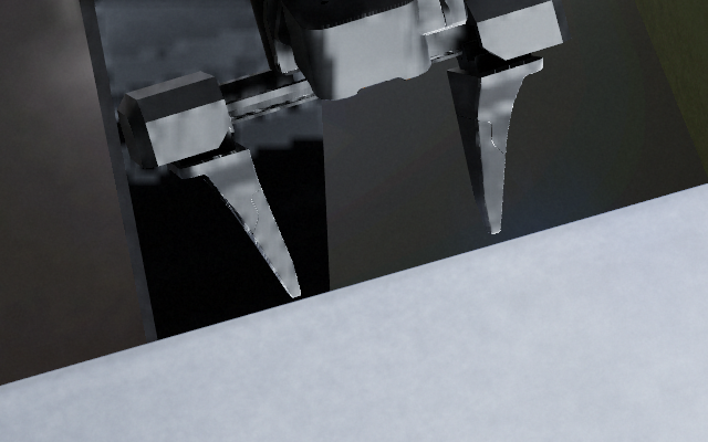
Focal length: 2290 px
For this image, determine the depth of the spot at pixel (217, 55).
In this image, the depth of the spot at pixel (217, 55) is roughly 149 cm.

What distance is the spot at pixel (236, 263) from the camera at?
The z-distance from the camera to the spot at pixel (236, 263) is 172 cm.

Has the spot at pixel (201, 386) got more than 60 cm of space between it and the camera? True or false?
True.

